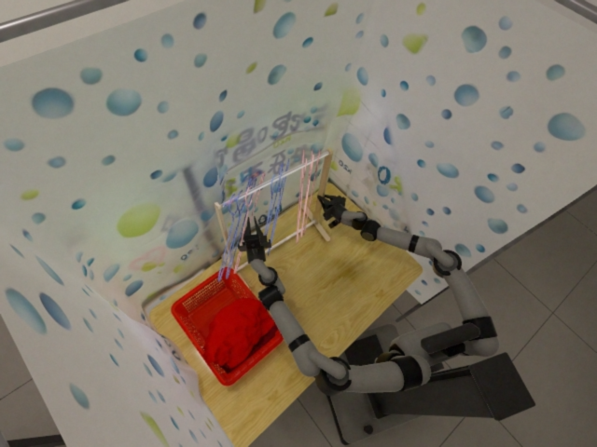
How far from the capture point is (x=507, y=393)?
82.7cm

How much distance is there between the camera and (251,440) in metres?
1.148

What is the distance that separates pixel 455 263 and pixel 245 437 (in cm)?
90.6

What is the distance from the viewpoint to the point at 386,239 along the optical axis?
1244mm

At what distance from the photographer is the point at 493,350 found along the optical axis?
1.031 meters

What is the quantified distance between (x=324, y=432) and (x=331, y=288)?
92.2 centimetres

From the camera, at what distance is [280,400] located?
47.60 inches

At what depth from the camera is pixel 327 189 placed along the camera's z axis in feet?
5.418

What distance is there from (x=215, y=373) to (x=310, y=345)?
15.39 inches

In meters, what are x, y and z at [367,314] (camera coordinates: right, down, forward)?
(0.274, 0.364, 1.379)

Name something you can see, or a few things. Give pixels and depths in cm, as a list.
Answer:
- red garments (255, 348): 120.1 cm
- clothes rack (327, 164): 122.2 cm

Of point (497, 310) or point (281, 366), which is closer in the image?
point (281, 366)

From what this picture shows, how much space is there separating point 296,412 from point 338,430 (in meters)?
0.239

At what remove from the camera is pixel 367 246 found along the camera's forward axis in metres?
1.524

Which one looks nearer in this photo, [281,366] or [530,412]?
[281,366]

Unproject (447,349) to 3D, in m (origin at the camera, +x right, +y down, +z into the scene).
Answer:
(0.426, 0.362, 0.988)

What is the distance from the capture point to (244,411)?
1186 millimetres

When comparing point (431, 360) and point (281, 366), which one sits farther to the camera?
point (281, 366)
